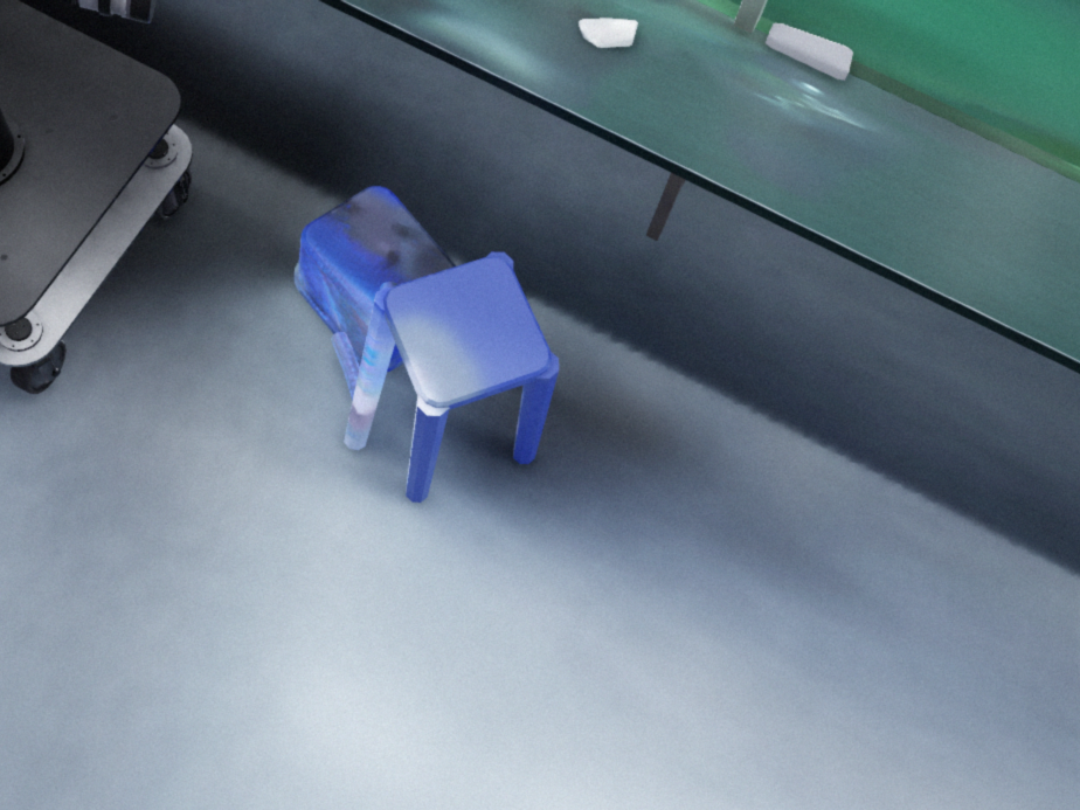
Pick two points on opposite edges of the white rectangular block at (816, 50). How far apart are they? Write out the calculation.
True size ~ 15.2 cm
Endpoints: (770, 29), (849, 66)
Apparent size = sqrt((849 - 770)**2 + (66 - 29)**2) = 87 px
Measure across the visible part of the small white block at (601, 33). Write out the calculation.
True size ~ 9.2 cm
Endpoints: (582, 33), (635, 33)
Apparent size = 635 - 582 = 53 px
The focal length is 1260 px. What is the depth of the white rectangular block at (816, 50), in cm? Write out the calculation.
Depth = focal length * true size / apparent size = 1260 * 15.2 / 87 = 220.1 cm
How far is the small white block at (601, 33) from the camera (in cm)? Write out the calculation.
Depth = focal length * true size / apparent size = 1260 * 9.2 / 53 = 218.7 cm
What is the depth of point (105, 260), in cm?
254.8
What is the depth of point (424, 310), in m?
2.304
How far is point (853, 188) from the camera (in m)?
2.132
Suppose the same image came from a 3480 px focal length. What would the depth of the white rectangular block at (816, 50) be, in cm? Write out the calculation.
Depth = focal length * true size / apparent size = 3480 * 15.2 / 87 = 608.0 cm
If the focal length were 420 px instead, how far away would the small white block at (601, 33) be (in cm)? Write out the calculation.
Depth = focal length * true size / apparent size = 420 * 9.2 / 53 = 72.9 cm
